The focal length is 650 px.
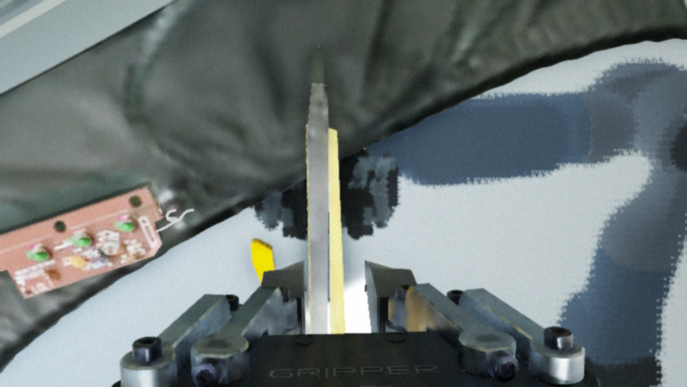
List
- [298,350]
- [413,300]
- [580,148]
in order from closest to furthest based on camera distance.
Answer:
[298,350], [413,300], [580,148]

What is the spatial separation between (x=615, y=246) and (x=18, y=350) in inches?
9.81

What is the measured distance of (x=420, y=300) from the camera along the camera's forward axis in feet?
0.51

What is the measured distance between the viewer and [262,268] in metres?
0.26

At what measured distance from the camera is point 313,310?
259mm

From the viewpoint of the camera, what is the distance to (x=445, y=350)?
138 millimetres

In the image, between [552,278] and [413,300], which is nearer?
[413,300]

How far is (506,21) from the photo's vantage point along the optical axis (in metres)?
0.25

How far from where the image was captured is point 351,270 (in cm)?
26.8

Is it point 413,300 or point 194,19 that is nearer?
point 413,300

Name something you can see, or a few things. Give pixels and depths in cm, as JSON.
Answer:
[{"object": "red brown circuit board", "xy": [40, 250], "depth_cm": 25.1}, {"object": "yellow grey utility knife", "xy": [325, 252], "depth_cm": 25.6}]

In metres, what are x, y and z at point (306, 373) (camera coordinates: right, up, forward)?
(-0.007, -0.035, 0.128)

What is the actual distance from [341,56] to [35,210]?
0.432ft

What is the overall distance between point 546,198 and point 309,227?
3.83 inches

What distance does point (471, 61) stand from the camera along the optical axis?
250mm

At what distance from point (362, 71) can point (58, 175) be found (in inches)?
4.84

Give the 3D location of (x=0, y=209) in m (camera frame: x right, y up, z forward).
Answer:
(-0.132, -0.006, 0.251)

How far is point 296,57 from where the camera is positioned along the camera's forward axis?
0.25 meters
